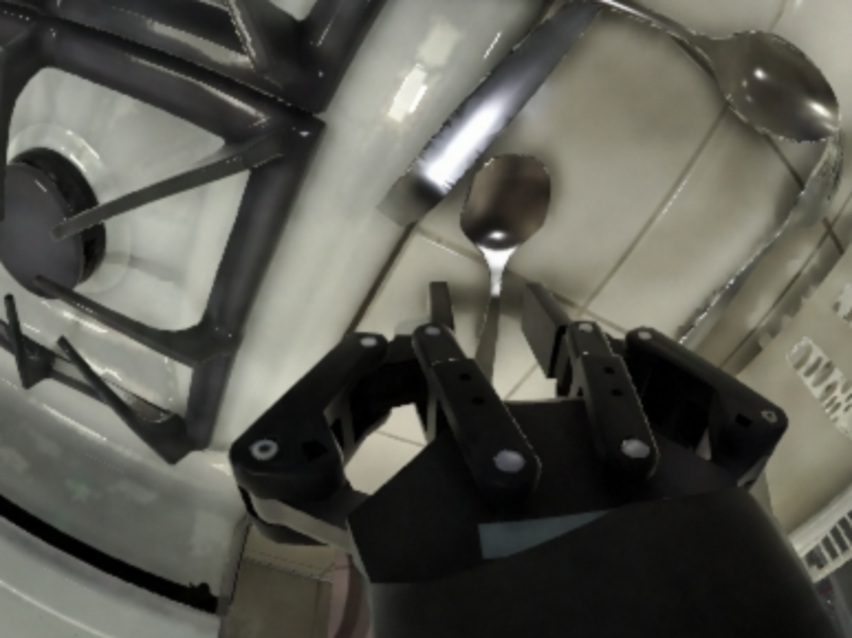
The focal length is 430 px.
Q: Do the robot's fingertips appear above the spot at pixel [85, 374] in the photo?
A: yes
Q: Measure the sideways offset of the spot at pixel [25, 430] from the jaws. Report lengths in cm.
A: left 32.1 cm
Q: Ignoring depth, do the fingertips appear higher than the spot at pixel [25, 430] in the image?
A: yes
